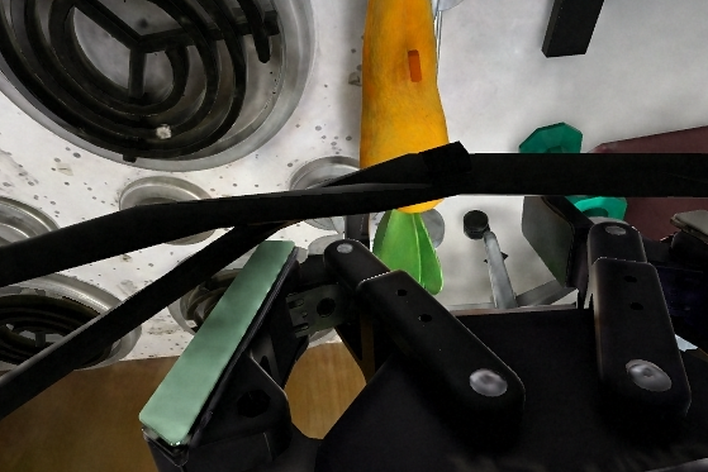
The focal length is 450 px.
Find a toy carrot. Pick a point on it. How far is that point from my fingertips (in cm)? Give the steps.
Where the fingertips would meet: pixel (441, 203), depth ~ 16.9 cm
Toy carrot: pixel (400, 86), depth ~ 16.6 cm
Forward = object depth - fingertip depth = 16.6 - 16.9 = -0.3 cm
Right of the fingertips ~ -1.6 cm
Down from the fingertips ~ -4.3 cm
Straight-line distance = sqrt(forward**2 + right**2 + down**2) = sqrt((-0.3)**2 + (-1.6)**2 + (-4.3)**2) = 4.6 cm
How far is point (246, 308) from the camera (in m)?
0.095
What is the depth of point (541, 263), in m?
1.296
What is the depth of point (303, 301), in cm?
11.7
